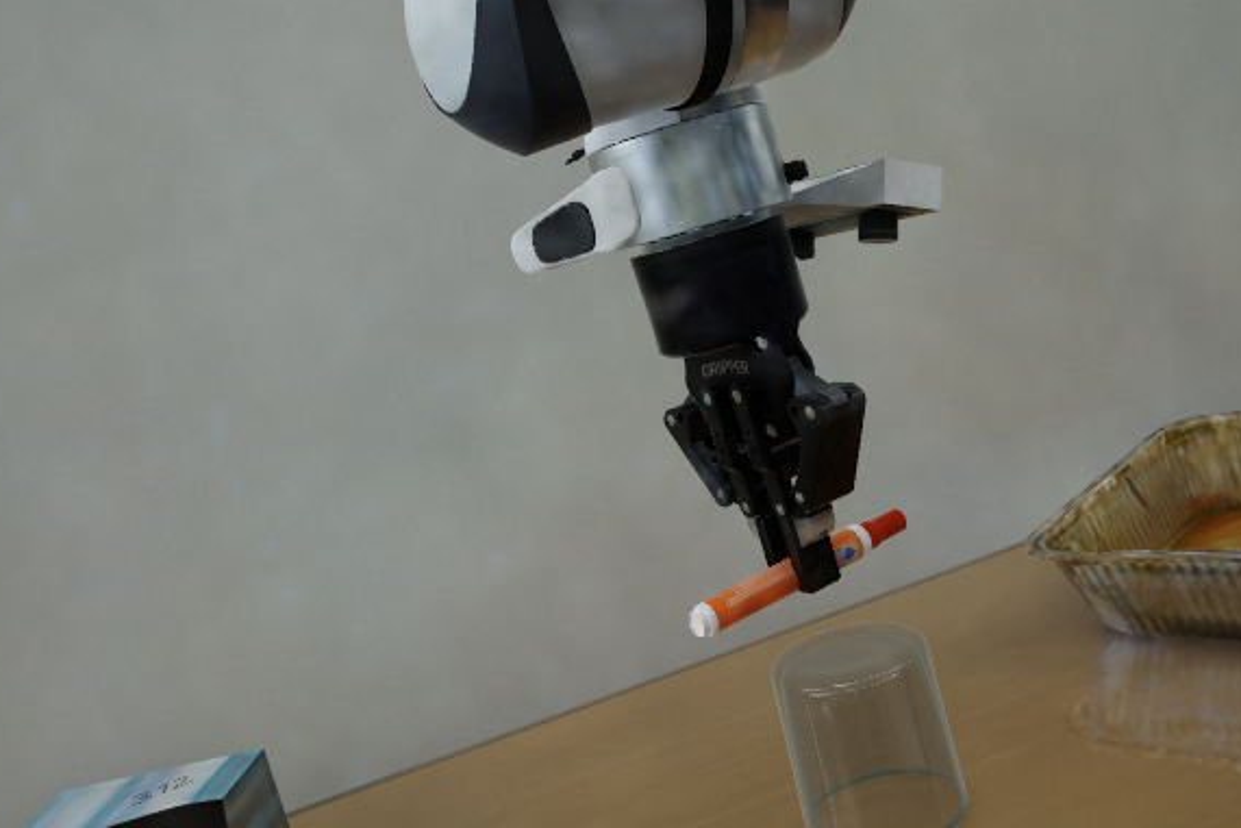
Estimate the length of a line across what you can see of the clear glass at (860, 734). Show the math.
Physical span: about 7.7 cm
Edges: (789, 751), (944, 715)
Span in pixels = sqrt((944 - 789)^2 + (751 - 715)^2) = 159 px
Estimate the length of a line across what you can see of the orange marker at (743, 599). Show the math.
Physical span: about 5.8 cm
Edges: (691, 627), (795, 572)
Span in pixels = sqrt((795 - 691)^2 + (627 - 572)^2) = 118 px
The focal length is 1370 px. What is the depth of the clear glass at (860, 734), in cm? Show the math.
Distance = focal length * physical span / span in pixels = 1370 * 7.7 / 159 = 66.3 cm
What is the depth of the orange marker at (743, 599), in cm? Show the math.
Distance = focal length * physical span / span in pixels = 1370 * 5.8 / 118 = 67.3 cm
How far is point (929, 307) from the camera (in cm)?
102.5
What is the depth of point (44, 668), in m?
0.86
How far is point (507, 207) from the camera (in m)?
0.93
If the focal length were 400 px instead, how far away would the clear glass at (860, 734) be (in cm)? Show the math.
Distance = focal length * physical span / span in pixels = 400 * 7.7 / 159 = 19.4 cm
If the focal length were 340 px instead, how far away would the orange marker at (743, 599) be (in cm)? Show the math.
Distance = focal length * physical span / span in pixels = 340 * 5.8 / 118 = 16.7 cm
